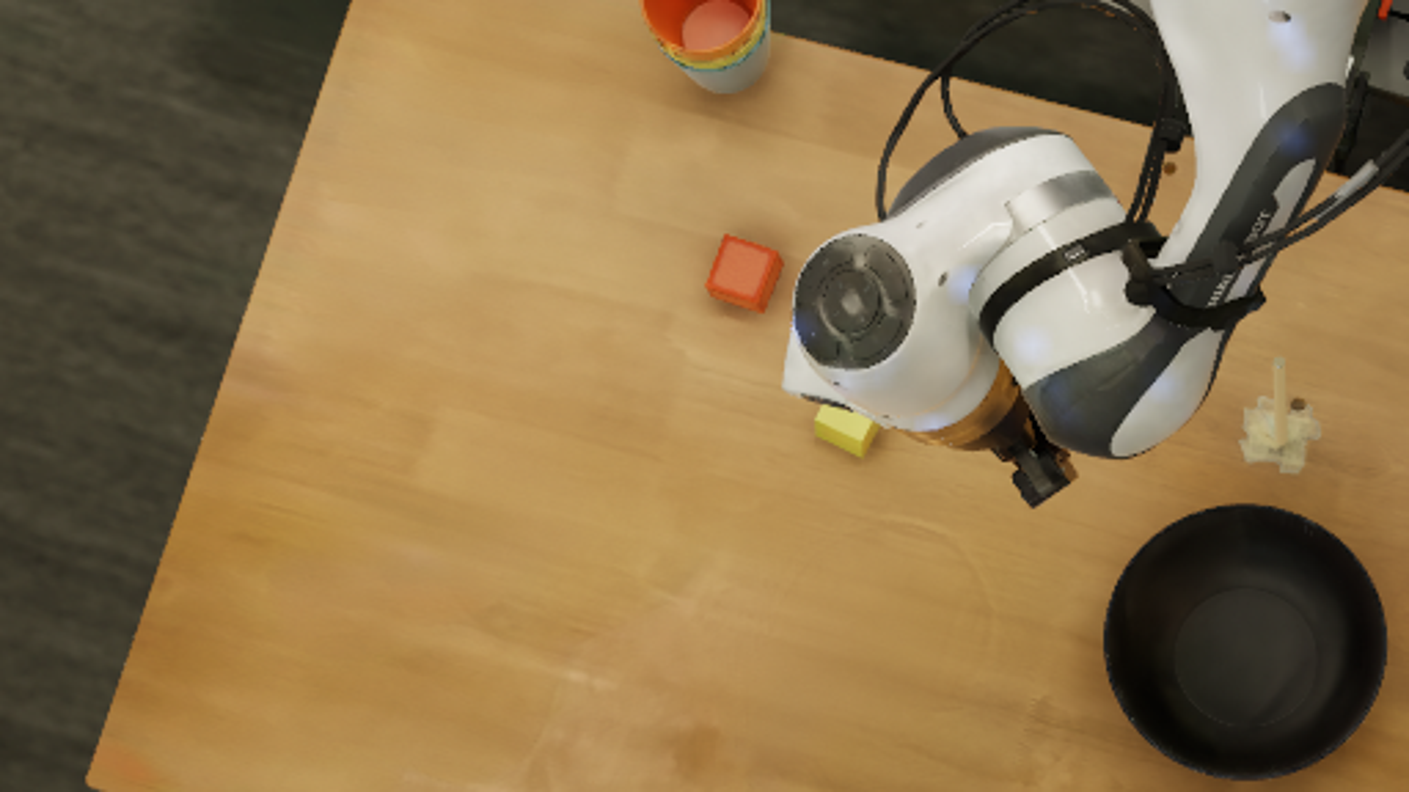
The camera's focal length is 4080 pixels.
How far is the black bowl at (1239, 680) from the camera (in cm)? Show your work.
Real span ≈ 17.0 cm
Opposite edges: (1104, 642), (1386, 642)
Span in pixels = 1386 - 1104 = 282 px
Distance = focal length * real span / span in pixels = 4080 * 17.0 / 282 = 246.0 cm
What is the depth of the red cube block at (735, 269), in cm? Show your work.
Real span ≈ 4.4 cm
Opposite edges: (712, 261), (776, 285)
Span in pixels = sqrt((776 - 712)^2 + (285 - 261)^2) = 68 px
Distance = focal length * real span / span in pixels = 4080 * 4.4 / 68 = 264.0 cm
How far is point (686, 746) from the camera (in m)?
2.565
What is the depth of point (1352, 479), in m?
2.544
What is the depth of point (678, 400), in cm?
261.6
